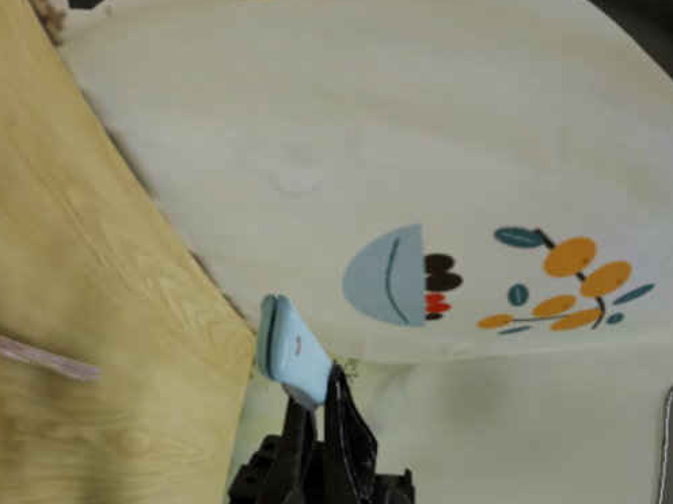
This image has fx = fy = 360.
Depth of the light blue folding knife located at (310, 371) from the viewer? Tell me briefly. Answer: About 10 cm.
What distance is point (132, 235) from the camera at? Tell me briefly. Answer: 26 cm, roughly.
Report the depth value at point (273, 481). Answer in a sentence. Answer: Its depth is about 13 cm.
Say the depth of point (177, 365). Tell me briefly. Answer: Depth: 34 cm.
Quick one: depth of the pink folding knife located at (25, 350)? Tell me briefly. Answer: Estimated at 14 cm.
Depth of point (278, 340) from the viewer? Tell me briefly. Answer: Approximately 8 cm.
Depth reading at point (68, 432)? Tell me briefly. Answer: 18 cm, roughly.
Has point (0, 140) got more than 7 cm of space between it and the camera? Yes or no? Answer: yes
